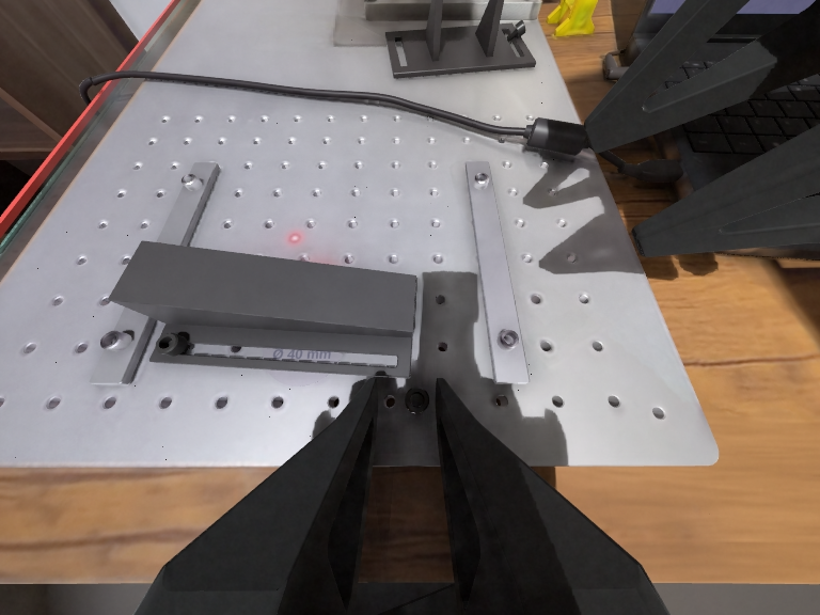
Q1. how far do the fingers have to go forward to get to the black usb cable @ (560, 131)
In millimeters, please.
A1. 116

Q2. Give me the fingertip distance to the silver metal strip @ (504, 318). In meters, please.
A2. 0.059

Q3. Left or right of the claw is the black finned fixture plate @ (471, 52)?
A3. right

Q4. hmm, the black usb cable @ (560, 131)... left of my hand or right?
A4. right

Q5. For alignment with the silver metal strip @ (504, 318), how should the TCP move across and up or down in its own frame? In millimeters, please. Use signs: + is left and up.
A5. -48, +17

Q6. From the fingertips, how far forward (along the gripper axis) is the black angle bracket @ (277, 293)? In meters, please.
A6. 0.023

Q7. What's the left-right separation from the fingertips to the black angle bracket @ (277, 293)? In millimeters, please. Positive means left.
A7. +57

